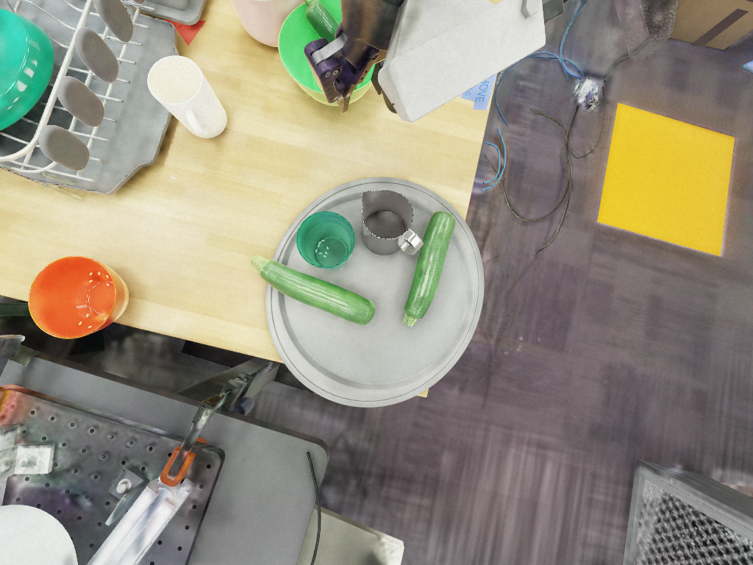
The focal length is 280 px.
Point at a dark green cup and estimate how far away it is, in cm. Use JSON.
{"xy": [314, 240], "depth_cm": 43.1}
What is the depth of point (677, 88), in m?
1.346
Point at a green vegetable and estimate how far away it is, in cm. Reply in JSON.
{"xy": [443, 221], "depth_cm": 41.9}
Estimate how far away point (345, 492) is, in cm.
108.8
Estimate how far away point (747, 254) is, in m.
1.280
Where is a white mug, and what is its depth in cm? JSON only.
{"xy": [187, 89], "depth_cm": 43.1}
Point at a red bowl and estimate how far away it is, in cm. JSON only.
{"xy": [96, 298], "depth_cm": 42.3}
